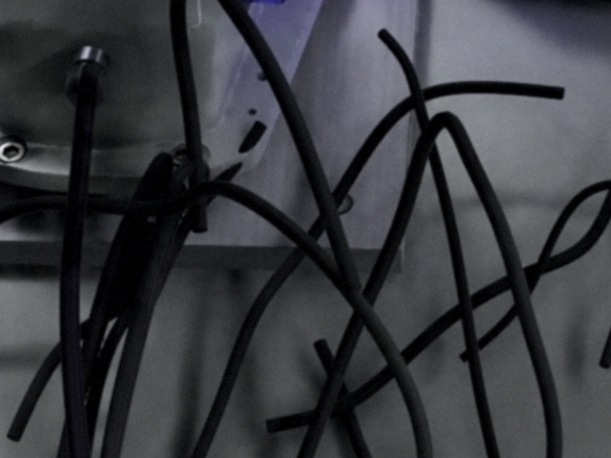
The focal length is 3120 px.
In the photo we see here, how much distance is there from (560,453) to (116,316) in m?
0.206

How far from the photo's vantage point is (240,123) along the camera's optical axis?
4.470 ft

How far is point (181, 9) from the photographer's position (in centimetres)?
128.4

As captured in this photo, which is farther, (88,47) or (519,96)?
(519,96)

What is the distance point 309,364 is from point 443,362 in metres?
0.057

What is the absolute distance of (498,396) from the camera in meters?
1.301

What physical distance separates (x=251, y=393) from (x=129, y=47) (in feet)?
0.512

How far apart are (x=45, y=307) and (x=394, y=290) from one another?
0.494 ft

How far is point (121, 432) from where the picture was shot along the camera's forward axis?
126.8cm

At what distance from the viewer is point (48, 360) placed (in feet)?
4.210

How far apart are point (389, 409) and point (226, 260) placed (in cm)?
10.7

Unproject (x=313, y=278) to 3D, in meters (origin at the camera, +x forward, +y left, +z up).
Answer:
(1.350, -0.003, -0.021)

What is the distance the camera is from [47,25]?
132.7 centimetres

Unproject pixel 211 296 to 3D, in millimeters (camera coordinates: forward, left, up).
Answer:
(1345, 41, -29)

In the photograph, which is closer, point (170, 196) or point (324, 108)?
point (170, 196)

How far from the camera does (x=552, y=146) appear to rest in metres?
1.401

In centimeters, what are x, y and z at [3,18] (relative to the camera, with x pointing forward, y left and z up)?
(133.3, 12.9, 9.0)

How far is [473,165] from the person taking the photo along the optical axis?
1.219m

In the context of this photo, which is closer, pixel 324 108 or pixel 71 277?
pixel 71 277

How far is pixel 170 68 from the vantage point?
133.1 centimetres

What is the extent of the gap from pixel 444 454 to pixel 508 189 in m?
0.154
